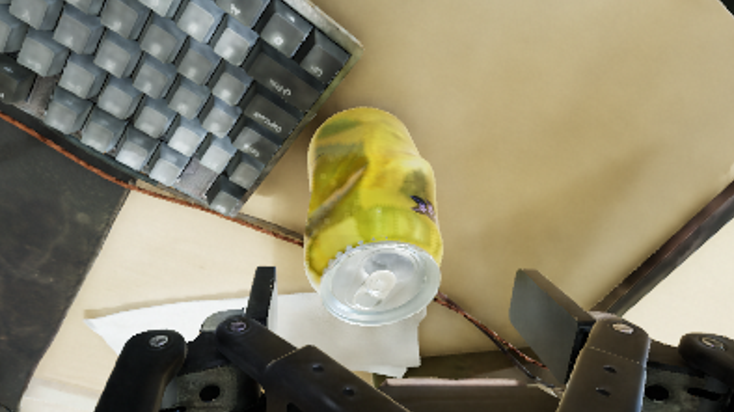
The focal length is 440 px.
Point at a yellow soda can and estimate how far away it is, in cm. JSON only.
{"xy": [382, 250], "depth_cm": 18.4}
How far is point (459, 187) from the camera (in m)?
0.307
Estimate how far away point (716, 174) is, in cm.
30.4
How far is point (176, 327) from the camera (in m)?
0.405
